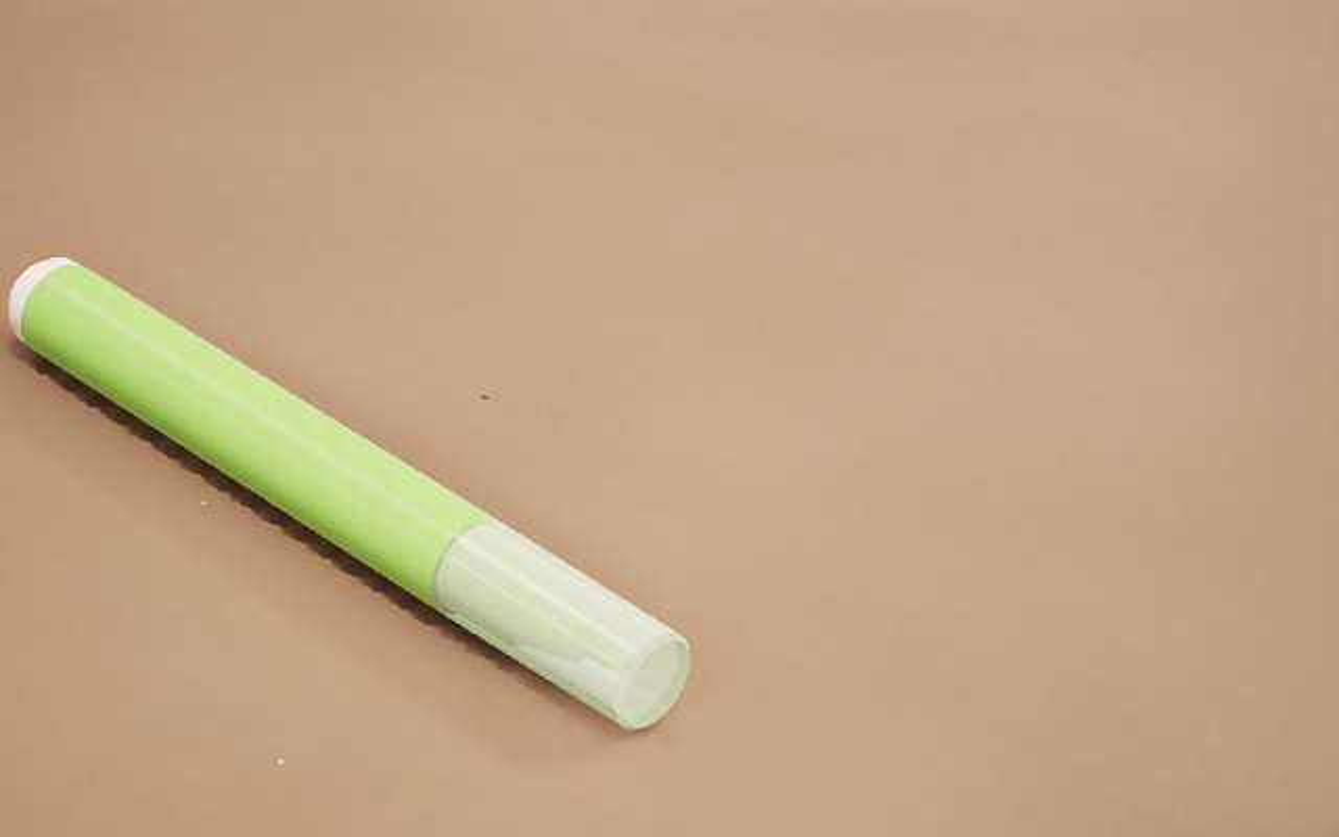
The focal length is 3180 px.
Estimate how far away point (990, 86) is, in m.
0.616
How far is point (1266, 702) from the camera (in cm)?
44.4
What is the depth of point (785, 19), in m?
0.632
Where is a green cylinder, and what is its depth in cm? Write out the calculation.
Location: (120, 348)
Edge pixels: (213, 464), (267, 379)
Size in the image = sqrt((267 - 213)^2 + (464 - 379)^2) = 101 px
True size ≈ 1.4 cm
Distance = focal length * true size / size in the image = 3180 * 1.4 / 101 = 44.1 cm
